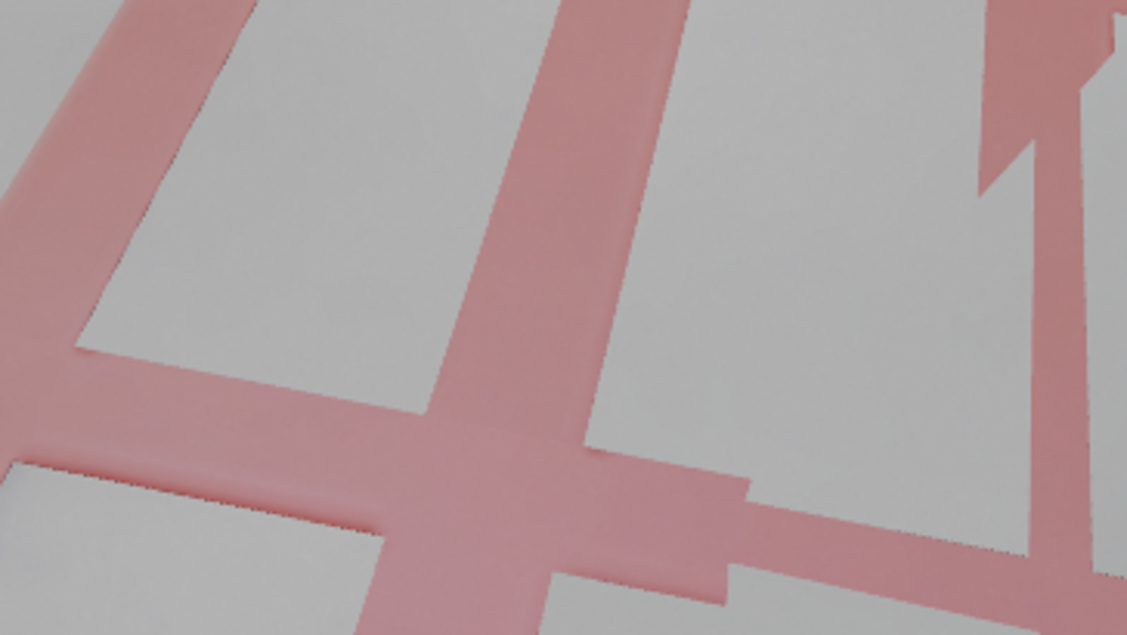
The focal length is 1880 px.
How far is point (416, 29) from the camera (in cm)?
32.4
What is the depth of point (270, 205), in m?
0.290
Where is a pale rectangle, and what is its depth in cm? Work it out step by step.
Position in the image: (428, 54)
Opposite edges: (208, 97), (498, 194)
Size in pixels = sqrt((498 - 208)^2 + (194 - 97)^2) = 306 px
Actual size: about 5.2 cm
Depth = focal length * actual size / size in pixels = 1880 * 5.2 / 306 = 31.9 cm
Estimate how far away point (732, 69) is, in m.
0.319
